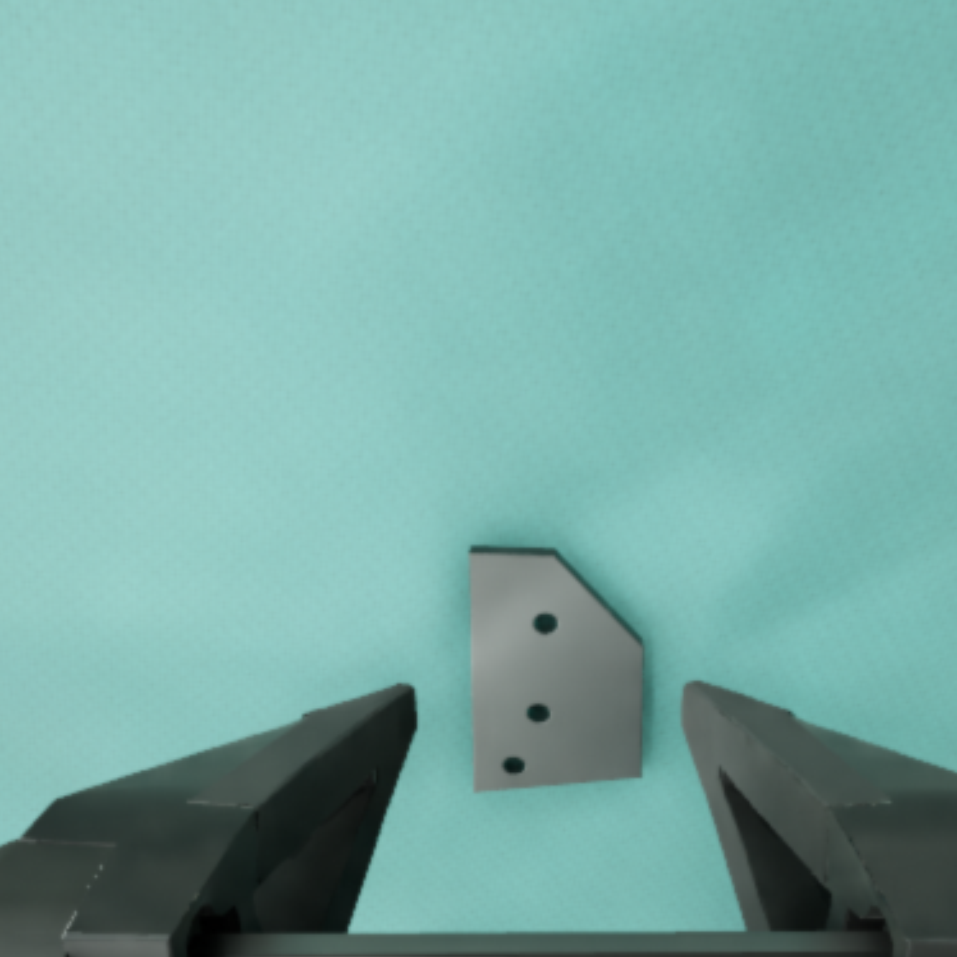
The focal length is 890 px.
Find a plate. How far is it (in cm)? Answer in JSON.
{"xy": [592, 648], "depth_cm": 19.0}
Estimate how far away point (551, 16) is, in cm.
14.3
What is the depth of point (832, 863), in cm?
10.7
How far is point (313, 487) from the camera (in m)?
0.179
